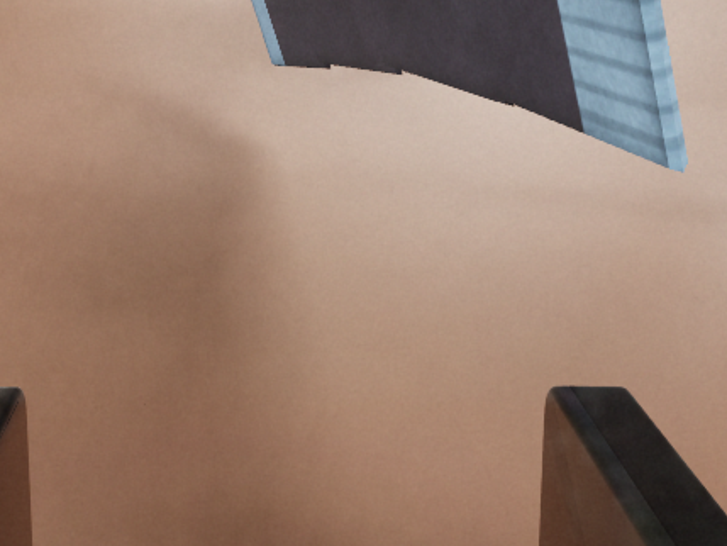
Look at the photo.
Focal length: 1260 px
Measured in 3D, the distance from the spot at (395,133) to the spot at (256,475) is 0.16 m.
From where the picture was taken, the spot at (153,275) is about 0.51 m away.
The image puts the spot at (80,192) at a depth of 0.52 m.
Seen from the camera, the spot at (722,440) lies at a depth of 0.51 m.
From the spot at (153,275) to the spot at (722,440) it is 0.23 m.
